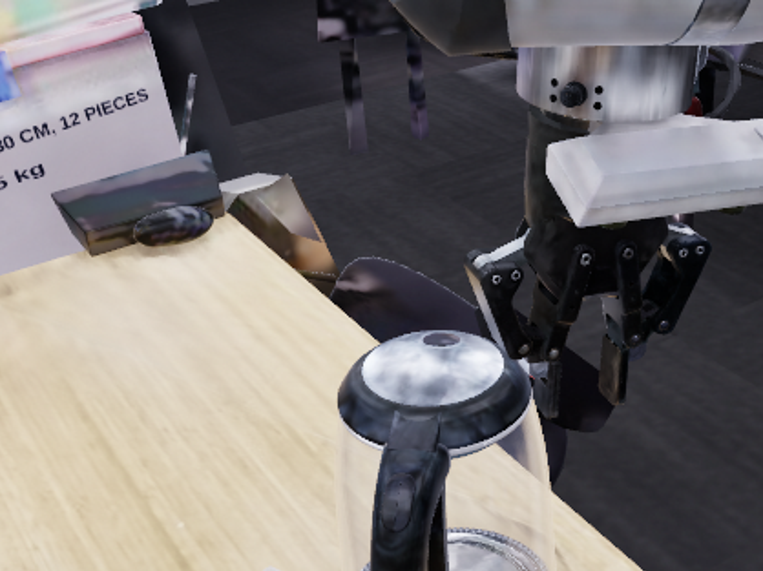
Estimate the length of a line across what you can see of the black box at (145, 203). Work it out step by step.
Real span ≈ 19.9 cm
Edge pixels: (67, 226), (219, 182)
Apparent span = √((219 − 67)² + (226 − 182)²) = 158 px
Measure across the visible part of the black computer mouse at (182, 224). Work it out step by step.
Real span ≈ 10.0 cm
Edge pixels: (134, 237), (213, 217)
Apparent span = √((213 − 134)² + (237 − 217)²) = 81 px
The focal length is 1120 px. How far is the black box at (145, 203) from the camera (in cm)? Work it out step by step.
Distance from the camera = focal length × real span ÷ apparent span = 1120 × 19.9 ÷ 158 = 141.1 cm
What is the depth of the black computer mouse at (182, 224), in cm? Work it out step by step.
Distance from the camera = focal length × real span ÷ apparent span = 1120 × 10.0 ÷ 81 = 138.3 cm
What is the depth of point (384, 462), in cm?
65.9
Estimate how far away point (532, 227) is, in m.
0.57
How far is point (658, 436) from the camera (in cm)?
227.3
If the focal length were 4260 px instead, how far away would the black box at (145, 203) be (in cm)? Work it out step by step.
Distance from the camera = focal length × real span ÷ apparent span = 4260 × 19.9 ÷ 158 = 536.5 cm
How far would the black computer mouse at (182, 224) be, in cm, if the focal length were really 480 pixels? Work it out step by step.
Distance from the camera = focal length × real span ÷ apparent span = 480 × 10.0 ÷ 81 = 59.3 cm
